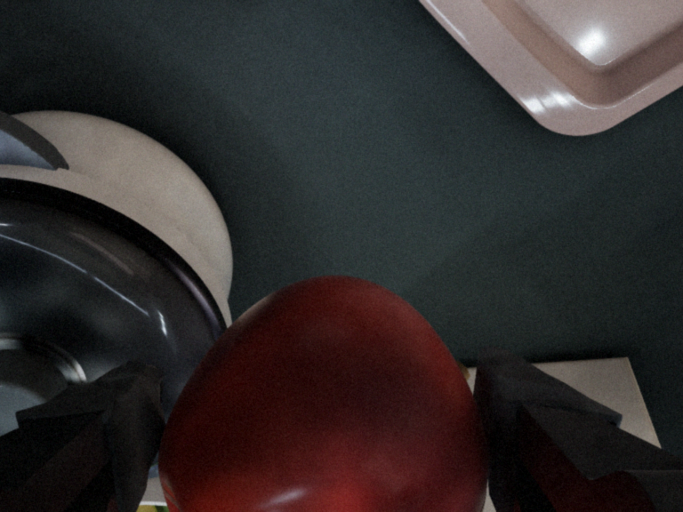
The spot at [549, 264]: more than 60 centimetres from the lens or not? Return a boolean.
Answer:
false
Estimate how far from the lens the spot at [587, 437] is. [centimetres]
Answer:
11.5 centimetres
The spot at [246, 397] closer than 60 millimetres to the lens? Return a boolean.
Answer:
false
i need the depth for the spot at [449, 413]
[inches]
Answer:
5.2 inches
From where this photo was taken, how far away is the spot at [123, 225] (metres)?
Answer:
0.217 metres
